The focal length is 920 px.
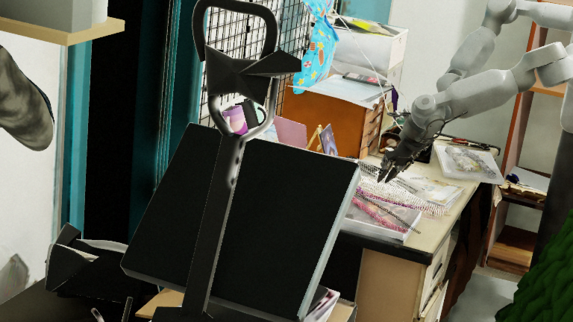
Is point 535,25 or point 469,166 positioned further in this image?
point 535,25

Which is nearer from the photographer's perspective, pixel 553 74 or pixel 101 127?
pixel 553 74

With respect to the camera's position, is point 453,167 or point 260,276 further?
point 453,167

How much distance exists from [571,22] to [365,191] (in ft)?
3.077

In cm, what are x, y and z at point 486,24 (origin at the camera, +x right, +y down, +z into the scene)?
(71.9, -48.8, 330.0)

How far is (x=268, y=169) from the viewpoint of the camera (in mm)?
1847

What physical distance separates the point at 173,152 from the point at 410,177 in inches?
33.51

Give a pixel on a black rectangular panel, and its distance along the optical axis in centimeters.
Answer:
(242,244), 175.6 centimeters

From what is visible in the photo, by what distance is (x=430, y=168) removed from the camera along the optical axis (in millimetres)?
3352

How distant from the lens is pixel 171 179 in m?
1.882

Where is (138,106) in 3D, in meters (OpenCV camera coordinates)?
(-0.440, -0.161, 2.730)

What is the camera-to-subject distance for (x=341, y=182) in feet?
5.884

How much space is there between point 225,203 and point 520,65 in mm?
1172

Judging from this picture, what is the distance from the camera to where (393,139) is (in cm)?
340.7

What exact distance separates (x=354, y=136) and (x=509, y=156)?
115.9 centimetres

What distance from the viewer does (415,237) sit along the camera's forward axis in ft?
9.041

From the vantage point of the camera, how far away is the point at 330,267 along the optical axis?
2.778 meters

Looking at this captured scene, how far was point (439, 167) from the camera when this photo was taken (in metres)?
3.373

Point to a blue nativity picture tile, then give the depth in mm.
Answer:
(324, 138), 3017 mm
